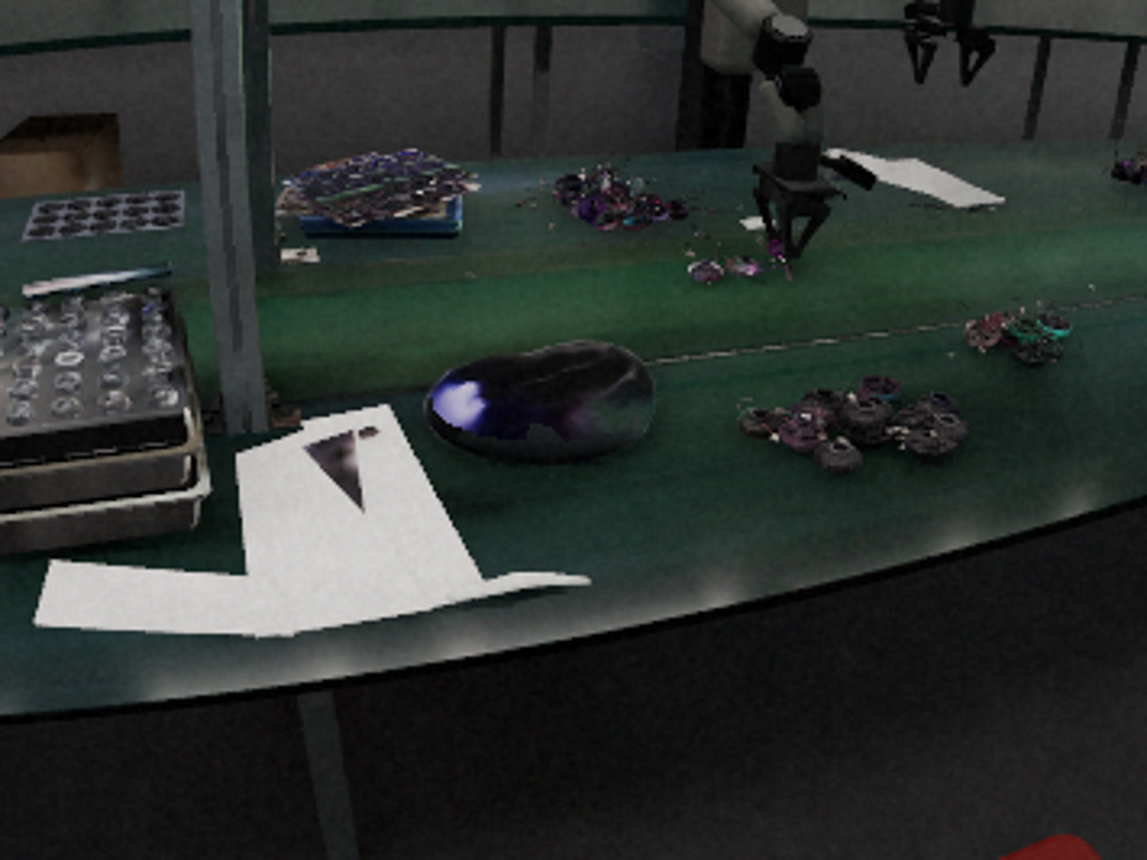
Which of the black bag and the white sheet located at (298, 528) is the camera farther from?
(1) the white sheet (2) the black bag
(2) the black bag
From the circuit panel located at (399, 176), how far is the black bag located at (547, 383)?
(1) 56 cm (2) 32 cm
(1) 56 cm
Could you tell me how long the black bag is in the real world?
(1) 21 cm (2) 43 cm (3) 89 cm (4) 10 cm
(1) 21 cm
